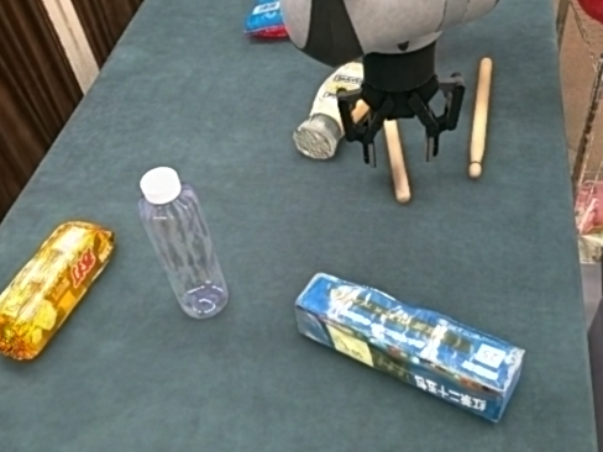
What's the minimum gripper opening that fits around the blue box, in centimetres? No need to be exact.
7 cm

Let me know the depth of the clear plastic bottle near [188, 226]. Use centimetres. No need to be exact.
59 cm

I want to know how far the yellow cracker pack near [74, 242] is from the blue box near [404, 346]. Use centimetres. No need to be exact.
39 cm

What's the end-to-end length of the yellow cracker pack, in centimetres? No need to be exact.
18 cm

Set the gripper width for the yellow cracker pack: how wide is it, in centimetres? No need to be exact.
7 cm

Any idea how wide the clear plastic bottle near [188, 226] is, in centimetres? No need to be exact.
5 cm

Need the blue box's length. Use centimetres. No need to be exact.
21 cm

